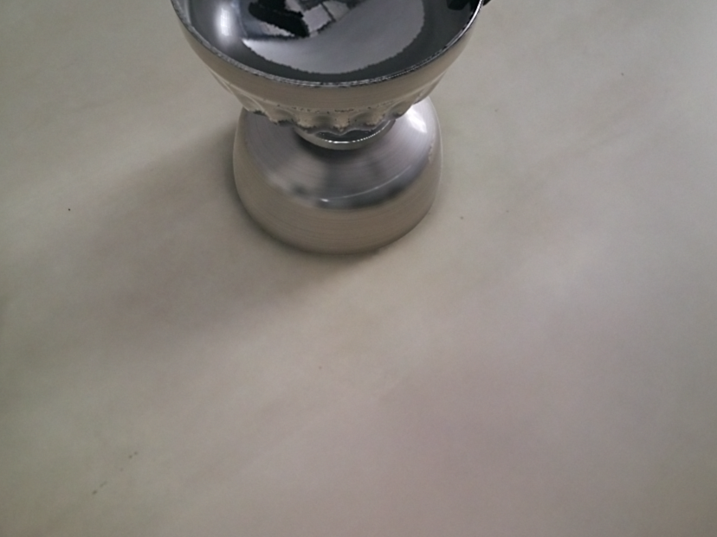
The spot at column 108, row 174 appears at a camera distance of 0.398 m.
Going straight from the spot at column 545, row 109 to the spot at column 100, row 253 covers 0.320 m.
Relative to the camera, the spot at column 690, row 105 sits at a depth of 0.450 m.
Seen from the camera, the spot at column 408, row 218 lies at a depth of 0.373 m.
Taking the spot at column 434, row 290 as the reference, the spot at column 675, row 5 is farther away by 0.124 m.
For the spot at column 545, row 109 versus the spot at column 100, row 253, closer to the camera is the spot at column 100, row 253.
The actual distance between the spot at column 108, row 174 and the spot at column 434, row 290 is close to 0.223 m.
